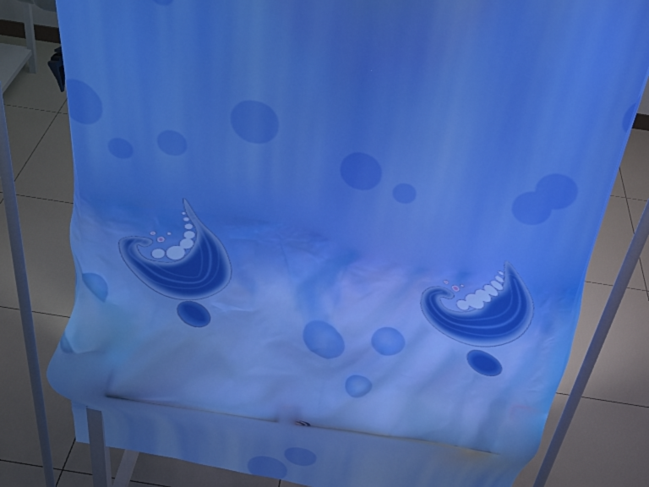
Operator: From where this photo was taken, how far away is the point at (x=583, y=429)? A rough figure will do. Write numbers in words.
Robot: Three hundred nine centimetres.
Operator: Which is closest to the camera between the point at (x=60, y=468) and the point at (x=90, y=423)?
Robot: The point at (x=90, y=423).
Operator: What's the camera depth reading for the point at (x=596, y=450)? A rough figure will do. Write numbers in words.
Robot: Three hundred two centimetres.
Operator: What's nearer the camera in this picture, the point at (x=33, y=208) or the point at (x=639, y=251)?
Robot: The point at (x=639, y=251).
